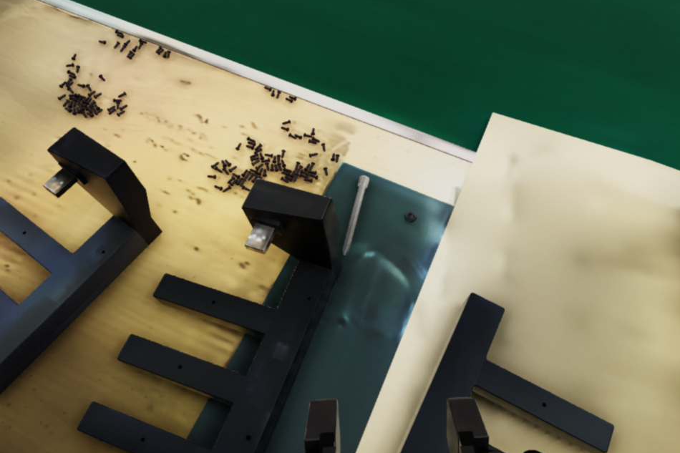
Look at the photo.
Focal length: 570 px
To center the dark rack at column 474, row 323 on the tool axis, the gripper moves 5.7 centimetres to the right and 5.0 centimetres down.
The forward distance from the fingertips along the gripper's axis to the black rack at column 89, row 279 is 17.0 centimetres.
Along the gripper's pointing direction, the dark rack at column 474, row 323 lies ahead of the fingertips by 14.2 centimetres.
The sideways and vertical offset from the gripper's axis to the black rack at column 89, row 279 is 17.0 centimetres to the left and 3.2 centimetres down.
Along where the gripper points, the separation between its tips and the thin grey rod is 21.8 centimetres.
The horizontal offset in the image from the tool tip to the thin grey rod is 0.9 centimetres to the left.
